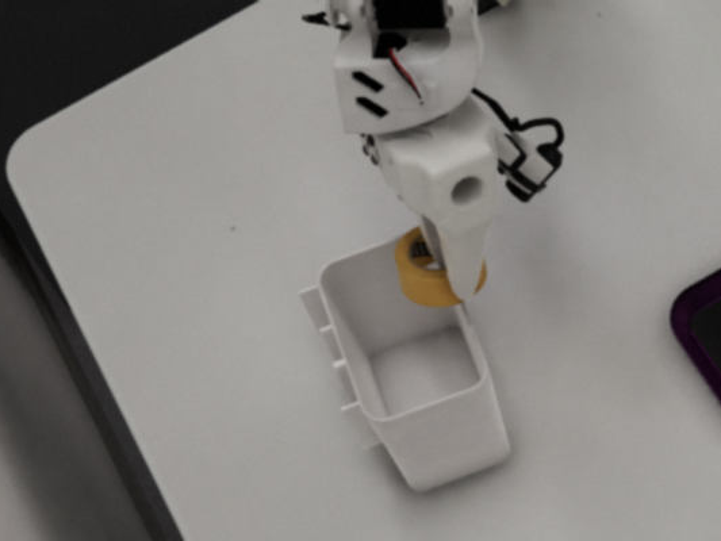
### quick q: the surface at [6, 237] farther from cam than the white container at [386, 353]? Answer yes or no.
yes

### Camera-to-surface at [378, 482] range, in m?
1.43

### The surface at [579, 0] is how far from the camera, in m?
1.53

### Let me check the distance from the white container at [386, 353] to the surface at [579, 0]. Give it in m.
0.23

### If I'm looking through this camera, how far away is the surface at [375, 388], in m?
1.43

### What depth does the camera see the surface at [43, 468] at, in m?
1.65

